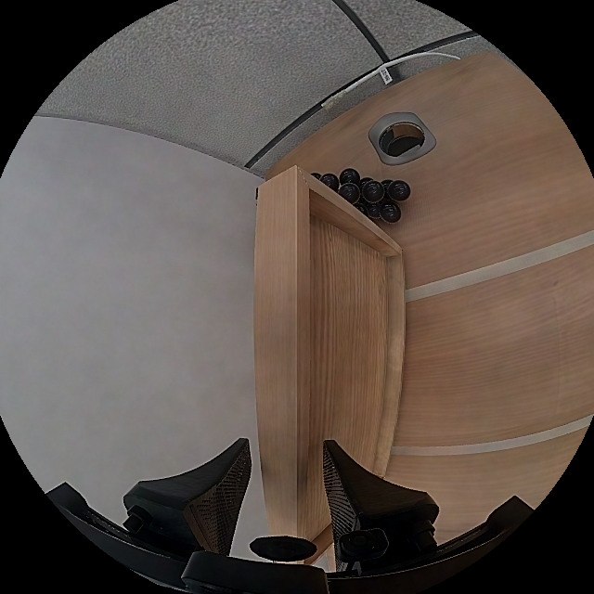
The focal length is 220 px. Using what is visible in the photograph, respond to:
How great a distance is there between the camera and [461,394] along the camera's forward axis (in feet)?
0.48

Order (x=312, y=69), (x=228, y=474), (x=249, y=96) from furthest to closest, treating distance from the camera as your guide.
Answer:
(x=249, y=96)
(x=312, y=69)
(x=228, y=474)

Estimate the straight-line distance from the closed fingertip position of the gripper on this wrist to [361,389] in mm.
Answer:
74

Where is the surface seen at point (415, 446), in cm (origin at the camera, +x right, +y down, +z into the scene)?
(12.2, 15.4, 16.7)

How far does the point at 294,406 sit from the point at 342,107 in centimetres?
35.0

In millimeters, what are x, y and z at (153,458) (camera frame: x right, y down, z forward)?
(-130, 146, 131)

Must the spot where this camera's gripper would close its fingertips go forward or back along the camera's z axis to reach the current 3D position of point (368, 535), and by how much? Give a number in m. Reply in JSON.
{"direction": "back", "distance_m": 0.072}

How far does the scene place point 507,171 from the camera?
0.370ft

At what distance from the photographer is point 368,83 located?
0.594 feet

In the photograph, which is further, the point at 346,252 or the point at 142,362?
the point at 142,362

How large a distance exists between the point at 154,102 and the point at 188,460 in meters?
0.41

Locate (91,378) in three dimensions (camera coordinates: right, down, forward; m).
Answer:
(-0.169, 0.067, 0.116)

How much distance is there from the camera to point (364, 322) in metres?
0.15

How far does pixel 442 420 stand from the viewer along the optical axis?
6.07 inches

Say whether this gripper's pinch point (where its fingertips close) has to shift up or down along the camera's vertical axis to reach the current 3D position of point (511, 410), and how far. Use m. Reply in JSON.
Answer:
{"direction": "down", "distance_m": 0.018}

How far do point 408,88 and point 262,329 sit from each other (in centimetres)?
33.4

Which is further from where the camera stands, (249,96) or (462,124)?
(249,96)

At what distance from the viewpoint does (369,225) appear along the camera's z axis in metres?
0.13

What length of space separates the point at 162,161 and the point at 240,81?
140 mm

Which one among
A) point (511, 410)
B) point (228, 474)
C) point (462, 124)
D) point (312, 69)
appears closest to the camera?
point (228, 474)

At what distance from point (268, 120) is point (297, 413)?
0.34 metres

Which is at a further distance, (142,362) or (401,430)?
(401,430)

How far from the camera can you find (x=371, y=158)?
0.699 feet

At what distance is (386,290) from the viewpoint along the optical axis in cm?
19.4

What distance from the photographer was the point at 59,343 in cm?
10.1

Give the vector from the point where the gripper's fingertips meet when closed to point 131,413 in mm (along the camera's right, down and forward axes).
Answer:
(-138, 18, 36)

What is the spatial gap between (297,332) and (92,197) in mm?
243
